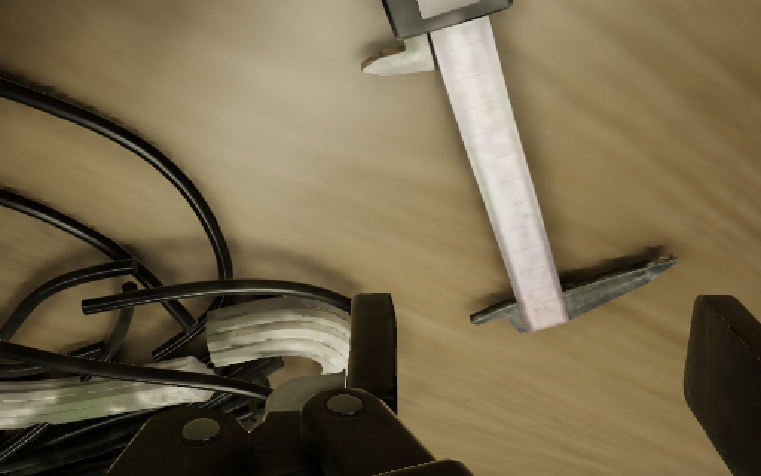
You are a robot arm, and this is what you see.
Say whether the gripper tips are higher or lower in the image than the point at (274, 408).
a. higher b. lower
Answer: a
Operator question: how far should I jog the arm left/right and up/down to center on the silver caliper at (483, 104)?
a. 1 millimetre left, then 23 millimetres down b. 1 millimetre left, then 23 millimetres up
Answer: b
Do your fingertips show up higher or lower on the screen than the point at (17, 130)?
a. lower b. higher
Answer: a
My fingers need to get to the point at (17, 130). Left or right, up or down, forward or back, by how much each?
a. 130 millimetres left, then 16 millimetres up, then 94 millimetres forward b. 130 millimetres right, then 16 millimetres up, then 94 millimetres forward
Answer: a
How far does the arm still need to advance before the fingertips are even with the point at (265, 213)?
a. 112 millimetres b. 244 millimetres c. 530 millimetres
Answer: a
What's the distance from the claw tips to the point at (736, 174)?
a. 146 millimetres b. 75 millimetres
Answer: a
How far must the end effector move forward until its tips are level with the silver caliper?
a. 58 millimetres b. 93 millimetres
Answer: b
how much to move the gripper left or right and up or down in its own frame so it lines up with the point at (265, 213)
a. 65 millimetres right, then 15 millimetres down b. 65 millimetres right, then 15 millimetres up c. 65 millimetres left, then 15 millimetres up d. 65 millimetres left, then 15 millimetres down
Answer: d
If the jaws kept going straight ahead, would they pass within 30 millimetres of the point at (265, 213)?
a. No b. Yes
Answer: a
